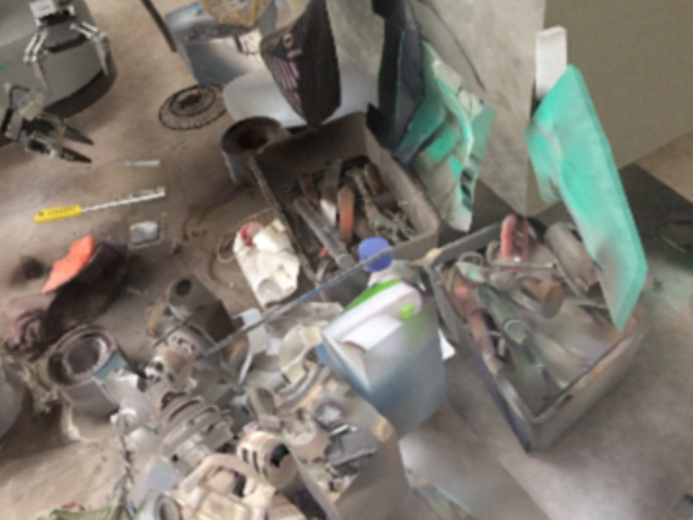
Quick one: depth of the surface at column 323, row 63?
The range from the camera to the surface at column 323, row 63 is 120 cm.
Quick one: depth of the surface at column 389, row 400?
By my estimate, the surface at column 389, row 400 is 87 cm from the camera.
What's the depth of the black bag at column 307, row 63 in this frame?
The camera sees the black bag at column 307, row 63 at a depth of 122 cm.
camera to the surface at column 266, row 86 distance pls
By my estimate, the surface at column 266, row 86 is 152 cm from the camera.
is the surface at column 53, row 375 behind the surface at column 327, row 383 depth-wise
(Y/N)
Y
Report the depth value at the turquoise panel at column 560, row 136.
The turquoise panel at column 560, row 136 lies at roughly 94 cm from the camera.
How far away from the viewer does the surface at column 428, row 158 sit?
The surface at column 428, row 158 has a depth from the camera of 117 cm.
